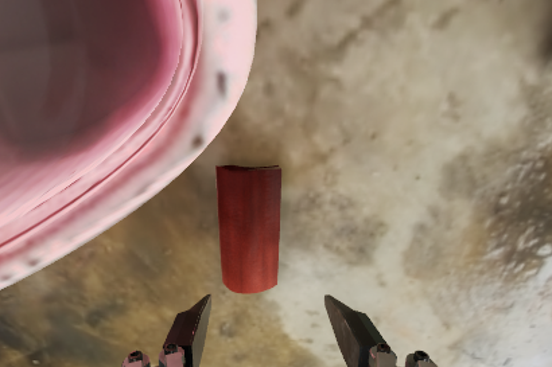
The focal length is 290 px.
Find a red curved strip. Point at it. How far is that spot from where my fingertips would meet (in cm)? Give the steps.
Where the fingertips would meet: pixel (268, 297), depth ≈ 18.6 cm
Red curved strip: pixel (237, 223), depth ≈ 20.4 cm
Ahead = object depth − fingertip depth = 20.4 − 18.6 = 1.8 cm
Right of the fingertips ≈ -2.0 cm
Down from the fingertips ≈ -4.6 cm
Distance = √(ahead² + right² + down²) = √(1.8² + (-2.0)² + (-4.6)²) = 5.3 cm
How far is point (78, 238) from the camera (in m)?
0.087
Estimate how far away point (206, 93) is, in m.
0.073
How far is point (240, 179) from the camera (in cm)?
19.4
